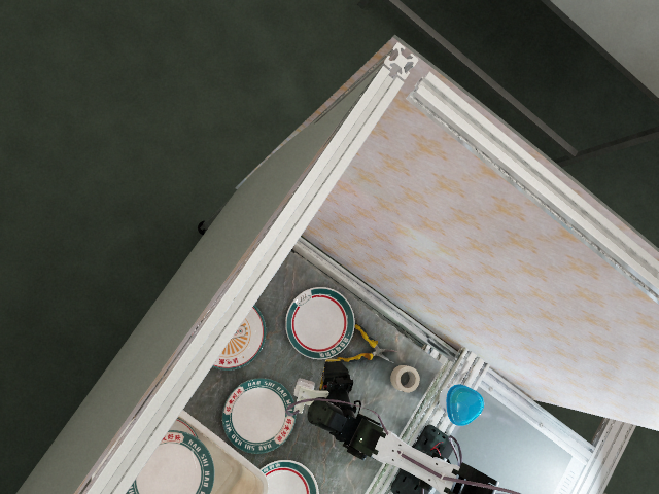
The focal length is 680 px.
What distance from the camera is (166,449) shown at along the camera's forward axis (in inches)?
55.75

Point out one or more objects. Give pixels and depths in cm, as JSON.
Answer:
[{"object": "white plate", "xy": [320, 319], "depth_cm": 171.1}, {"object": "white tape roll", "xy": [414, 373], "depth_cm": 174.4}]

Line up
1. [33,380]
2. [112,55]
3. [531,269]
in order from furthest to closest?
[112,55], [33,380], [531,269]

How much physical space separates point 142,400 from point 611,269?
0.64 meters

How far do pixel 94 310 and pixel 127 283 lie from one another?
139 mm

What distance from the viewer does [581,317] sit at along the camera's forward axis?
1143 millimetres

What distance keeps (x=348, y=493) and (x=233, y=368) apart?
0.44 m

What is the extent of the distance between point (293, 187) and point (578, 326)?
2.330 feet

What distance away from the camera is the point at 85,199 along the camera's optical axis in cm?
231.4

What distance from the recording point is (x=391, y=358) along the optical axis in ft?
5.80

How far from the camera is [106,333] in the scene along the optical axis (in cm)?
230.2

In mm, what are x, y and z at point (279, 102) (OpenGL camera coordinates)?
(-188, 544, -2543)

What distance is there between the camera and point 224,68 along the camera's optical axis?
98.08 inches

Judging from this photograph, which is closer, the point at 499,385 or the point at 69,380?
the point at 499,385

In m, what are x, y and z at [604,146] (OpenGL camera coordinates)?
(1.041, 0.379, -2.555)

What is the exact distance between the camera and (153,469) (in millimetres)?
1402

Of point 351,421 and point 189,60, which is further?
point 189,60

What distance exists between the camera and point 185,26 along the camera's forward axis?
2460mm
